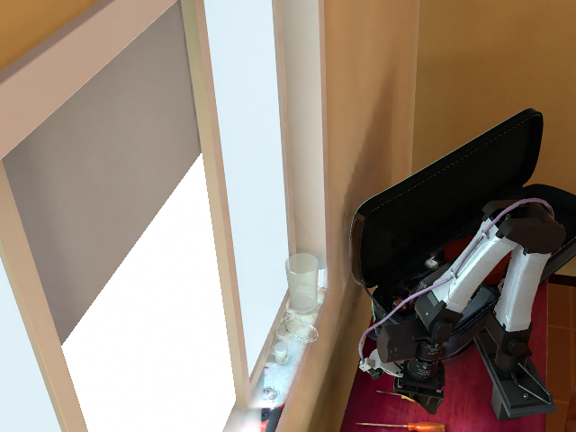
[request] What is the distance between the small jar at (283, 349) and the translucent glass at (302, 278), measured point to point?
A: 0.2 ft
B: 0.7 ft
C: 0.5 ft
D: 0.4 ft
[reply] C
[request] From where this photo was taken, how far away is the translucent glass at (302, 278)?
A: 8.4 ft
B: 5.1 ft
C: 1.9 ft
D: 3.1 ft
[reply] B
[request] I'm trying to figure out if the surface at (128, 165) or the orange handled screwdriver at (431, 427) is closer to the camera. Which?
A: the orange handled screwdriver at (431, 427)
B: the surface at (128, 165)
[reply] B
[request] Who is nearer to the camera, the surface at (78, 104) or the small jar at (283, 349)?
A: the small jar at (283, 349)
B: the surface at (78, 104)
[reply] B
[request] distance camera the surface at (396, 238)
A: 6.4 ft
B: 4.5 ft
C: 9.2 ft
D: 13.2 ft
[reply] A
